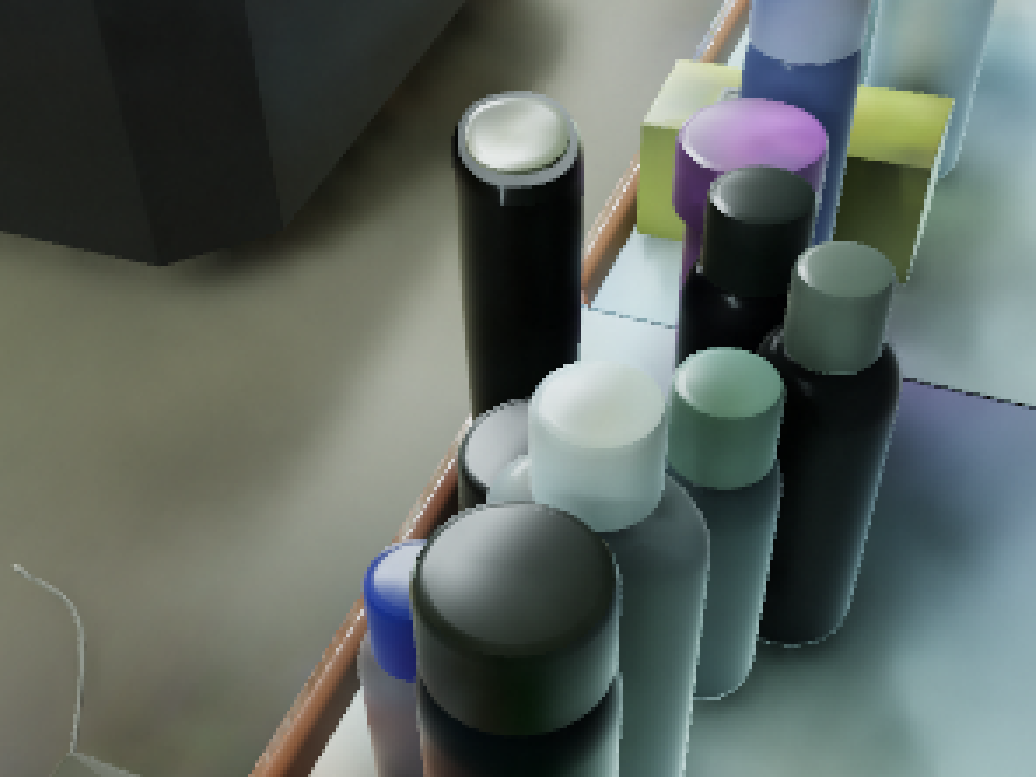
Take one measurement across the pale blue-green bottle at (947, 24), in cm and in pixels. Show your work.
Physical size ≈ 5.9 cm
Edge pixels: (878, 8), (987, 34)
Size in the image = sqrt((987 - 878)^2 + (34 - 8)^2) = 112 px
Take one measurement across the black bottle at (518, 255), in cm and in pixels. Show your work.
Physical size ≈ 4.8 cm
Edge pixels: (459, 259), (583, 251)
Size in the image = sqrt((583 - 459)^2 + (259 - 251)^2) = 124 px
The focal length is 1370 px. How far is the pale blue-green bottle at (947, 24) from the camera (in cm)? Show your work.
Depth = focal length * physical size / size in the image = 1370 * 5.9 / 112 = 72.2 cm
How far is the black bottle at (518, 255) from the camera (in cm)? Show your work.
Depth = focal length * physical size / size in the image = 1370 * 4.8 / 124 = 53.0 cm
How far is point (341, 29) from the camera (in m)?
0.946
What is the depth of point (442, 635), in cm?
34.4
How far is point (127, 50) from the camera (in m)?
0.813
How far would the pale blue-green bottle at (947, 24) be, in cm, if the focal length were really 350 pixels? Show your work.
Depth = focal length * physical size / size in the image = 350 * 5.9 / 112 = 18.4 cm
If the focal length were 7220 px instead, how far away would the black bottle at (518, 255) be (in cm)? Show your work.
Depth = focal length * physical size / size in the image = 7220 * 4.8 / 124 = 279.5 cm
